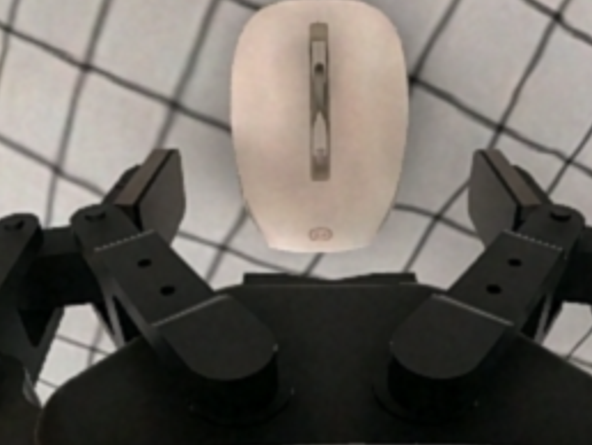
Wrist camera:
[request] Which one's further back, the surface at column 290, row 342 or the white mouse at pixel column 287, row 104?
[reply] white mouse at pixel column 287, row 104
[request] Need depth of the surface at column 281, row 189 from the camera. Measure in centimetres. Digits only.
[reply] 16.9
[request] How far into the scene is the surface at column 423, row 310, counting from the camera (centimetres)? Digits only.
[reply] 7.0
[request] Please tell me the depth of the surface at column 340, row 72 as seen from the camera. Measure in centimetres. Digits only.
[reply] 15.6
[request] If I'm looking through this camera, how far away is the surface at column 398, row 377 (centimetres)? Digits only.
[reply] 6.3
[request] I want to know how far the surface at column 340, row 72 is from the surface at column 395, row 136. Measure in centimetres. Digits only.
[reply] 2.8
